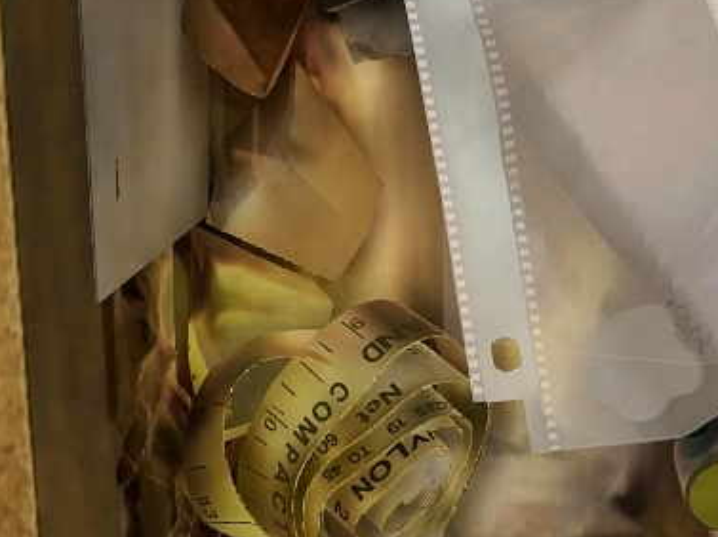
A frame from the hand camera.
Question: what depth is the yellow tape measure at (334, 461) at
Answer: The yellow tape measure at (334, 461) has a depth from the camera of 0.259 m.

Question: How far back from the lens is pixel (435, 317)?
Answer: Along the camera's viewing axis, pixel (435, 317) is 0.288 m out.

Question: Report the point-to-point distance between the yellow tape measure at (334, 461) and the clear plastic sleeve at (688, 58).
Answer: distance from the yellow tape measure at (334, 461) to the clear plastic sleeve at (688, 58) is roughly 0.109 m

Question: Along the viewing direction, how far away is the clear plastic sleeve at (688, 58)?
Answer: The clear plastic sleeve at (688, 58) lies at roughly 0.250 m from the camera.

